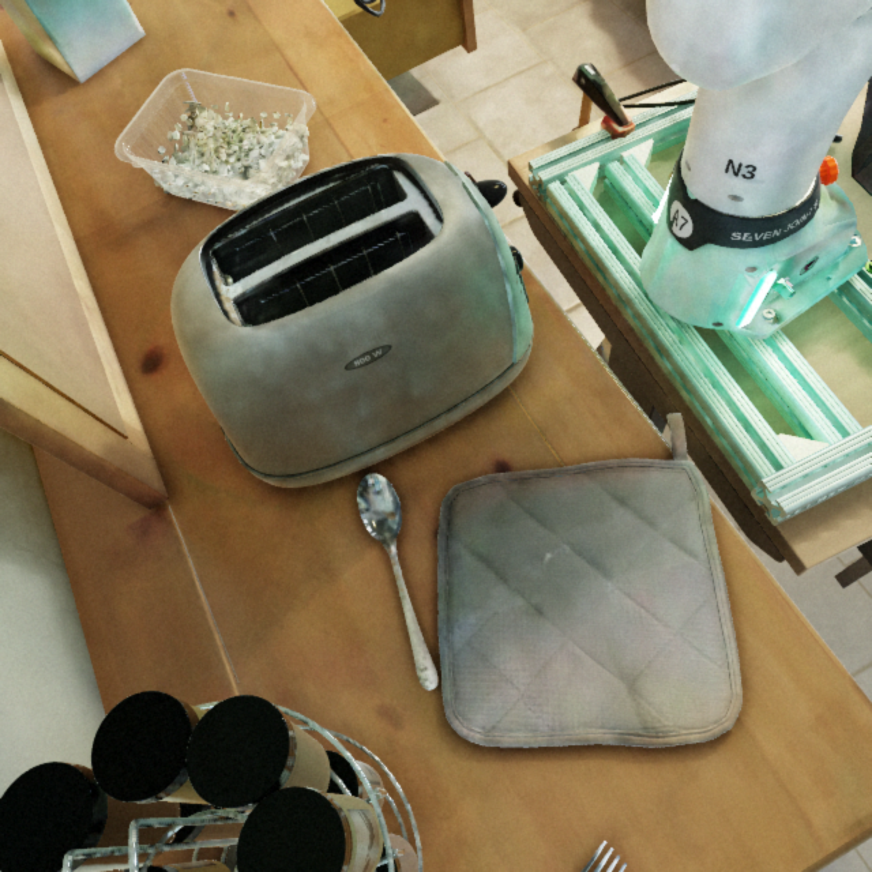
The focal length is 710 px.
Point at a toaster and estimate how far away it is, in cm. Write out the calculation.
Location: (352, 333)
Opposite edges: (199, 390), (505, 237)
Apparent size = sqrt((505 - 199)**2 + (390 - 237)**2) = 342 px
Actual size ~ 24.2 cm
Distance = focal length * actual size / apparent size = 710 * 24.2 / 342 = 50.2 cm
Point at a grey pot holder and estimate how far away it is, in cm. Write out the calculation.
Location: (602, 590)
Opposite edges: (438, 619), (723, 572)
Apparent size = sqrt((723 - 438)**2 + (619 - 572)**2) = 289 px
Actual size ~ 21.4 cm
Distance = focal length * actual size / apparent size = 710 * 21.4 / 289 = 52.6 cm
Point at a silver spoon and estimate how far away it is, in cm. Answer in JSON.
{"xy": [380, 515], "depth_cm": 59.2}
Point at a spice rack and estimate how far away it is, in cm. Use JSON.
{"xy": [215, 814], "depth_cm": 35.1}
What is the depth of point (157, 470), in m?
0.64
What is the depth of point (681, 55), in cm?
43.4
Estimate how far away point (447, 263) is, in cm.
48.0
